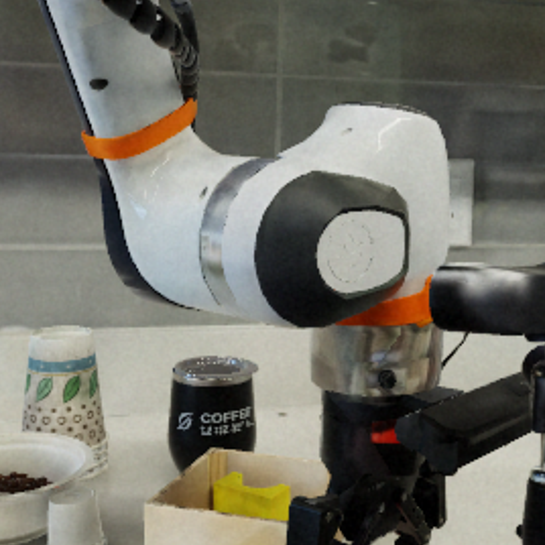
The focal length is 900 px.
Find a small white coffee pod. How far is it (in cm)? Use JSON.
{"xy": [72, 519], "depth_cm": 73.4}
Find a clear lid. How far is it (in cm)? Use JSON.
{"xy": [188, 369], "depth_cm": 91.4}
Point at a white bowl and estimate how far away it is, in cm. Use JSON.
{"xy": [59, 454], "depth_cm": 85.0}
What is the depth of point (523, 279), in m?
0.392
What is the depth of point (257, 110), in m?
1.104
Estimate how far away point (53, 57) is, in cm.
103.7
